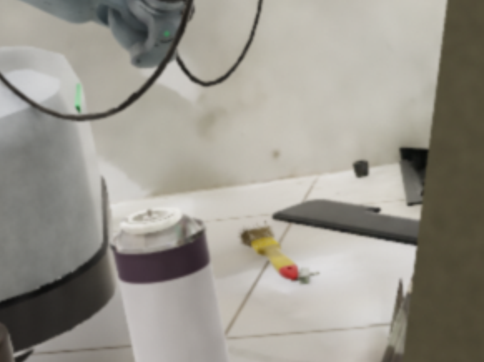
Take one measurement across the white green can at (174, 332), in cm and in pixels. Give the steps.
Real size ≈ 6.4 cm
Opposite edges: (131, 342), (222, 322)
Size in the image = √((222 − 131)² + (342 − 322)²) = 93 px
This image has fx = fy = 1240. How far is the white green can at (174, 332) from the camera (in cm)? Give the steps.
Distance from the camera = focal length × real size ÷ size in the image = 1240 × 6.4 ÷ 93 = 85.3 cm
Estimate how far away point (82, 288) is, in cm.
108.0
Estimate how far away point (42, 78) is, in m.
1.161
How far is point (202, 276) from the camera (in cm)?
84.5
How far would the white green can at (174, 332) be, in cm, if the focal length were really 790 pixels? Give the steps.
Distance from the camera = focal length × real size ÷ size in the image = 790 × 6.4 ÷ 93 = 54.4 cm
